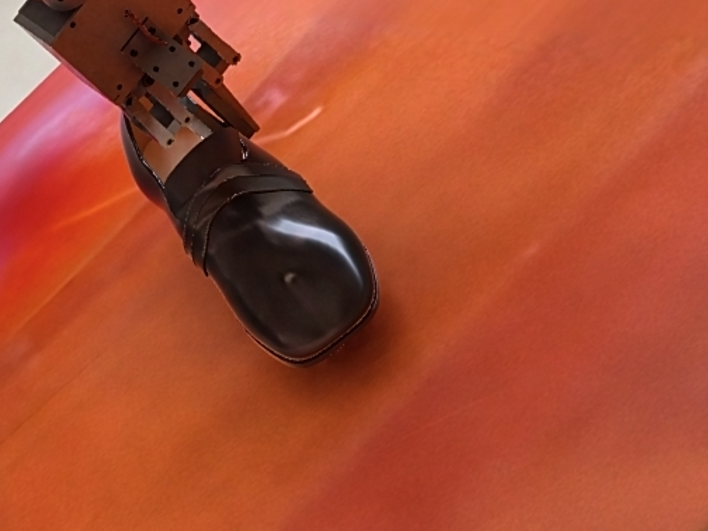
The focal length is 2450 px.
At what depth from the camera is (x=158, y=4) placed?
1.525m

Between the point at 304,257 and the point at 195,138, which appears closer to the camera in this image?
the point at 304,257

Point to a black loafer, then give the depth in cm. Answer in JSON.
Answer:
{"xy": [261, 236], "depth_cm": 158.3}

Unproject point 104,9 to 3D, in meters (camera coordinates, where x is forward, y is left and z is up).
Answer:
(1.496, 0.152, 0.156)

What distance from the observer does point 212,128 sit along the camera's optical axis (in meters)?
1.630

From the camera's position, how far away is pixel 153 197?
1.645 m

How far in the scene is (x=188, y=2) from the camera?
1.542 m

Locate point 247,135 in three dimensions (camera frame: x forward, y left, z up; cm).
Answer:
(165.8, 7.2, 8.8)

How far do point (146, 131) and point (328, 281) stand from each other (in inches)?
6.30

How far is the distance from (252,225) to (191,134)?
0.145 metres

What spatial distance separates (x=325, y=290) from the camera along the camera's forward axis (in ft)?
5.126

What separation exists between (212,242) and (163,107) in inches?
3.77

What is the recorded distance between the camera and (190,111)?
63.20 inches

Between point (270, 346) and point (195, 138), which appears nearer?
point (270, 346)

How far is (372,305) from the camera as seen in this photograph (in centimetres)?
156.2

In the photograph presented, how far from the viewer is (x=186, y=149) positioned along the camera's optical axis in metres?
1.701

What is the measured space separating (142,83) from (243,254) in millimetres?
128
